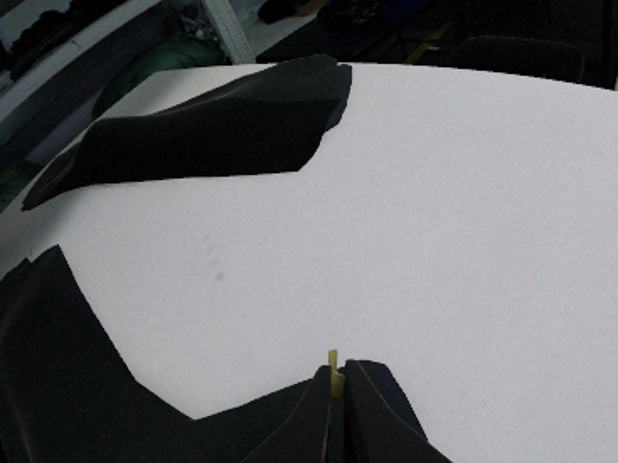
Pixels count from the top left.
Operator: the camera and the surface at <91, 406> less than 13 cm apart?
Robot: no
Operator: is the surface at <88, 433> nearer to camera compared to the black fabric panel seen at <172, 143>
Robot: yes
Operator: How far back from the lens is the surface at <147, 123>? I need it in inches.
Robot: 18.9 in
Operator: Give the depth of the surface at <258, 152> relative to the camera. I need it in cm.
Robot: 38.0 cm
